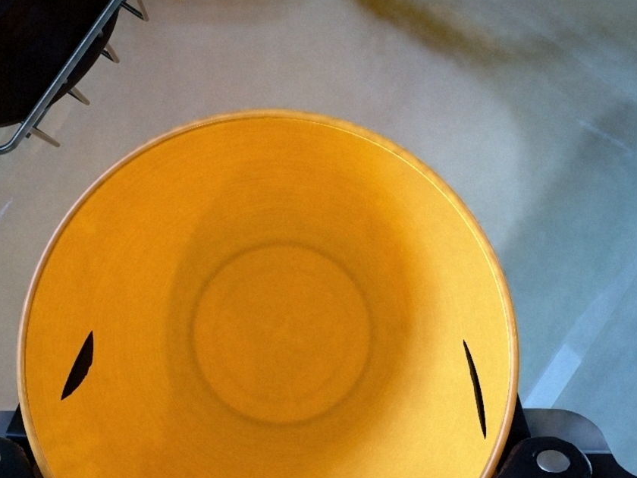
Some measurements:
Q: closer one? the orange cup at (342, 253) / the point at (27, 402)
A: the point at (27, 402)
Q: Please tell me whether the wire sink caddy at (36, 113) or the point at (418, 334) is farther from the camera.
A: the wire sink caddy at (36, 113)
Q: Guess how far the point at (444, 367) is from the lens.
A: 0.170 m
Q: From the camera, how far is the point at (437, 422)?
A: 0.164 m
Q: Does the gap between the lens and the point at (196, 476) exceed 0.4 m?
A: nope
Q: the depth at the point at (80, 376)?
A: 0.153 m
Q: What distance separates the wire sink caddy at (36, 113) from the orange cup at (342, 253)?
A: 0.166 m
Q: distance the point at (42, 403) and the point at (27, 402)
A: 0.005 m
